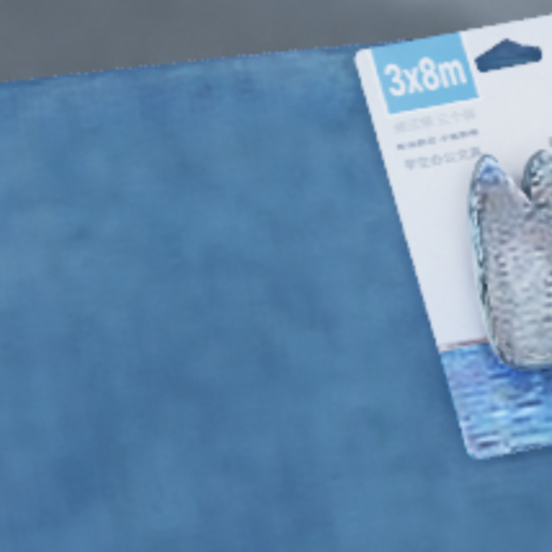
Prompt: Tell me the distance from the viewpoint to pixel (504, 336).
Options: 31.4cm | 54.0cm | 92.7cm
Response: 92.7cm

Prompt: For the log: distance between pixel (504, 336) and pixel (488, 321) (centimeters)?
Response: 1.0cm

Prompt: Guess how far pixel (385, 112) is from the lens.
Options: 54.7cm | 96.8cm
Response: 96.8cm

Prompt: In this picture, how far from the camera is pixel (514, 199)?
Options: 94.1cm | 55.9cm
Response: 94.1cm

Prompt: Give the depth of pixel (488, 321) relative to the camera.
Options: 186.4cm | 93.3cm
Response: 93.3cm

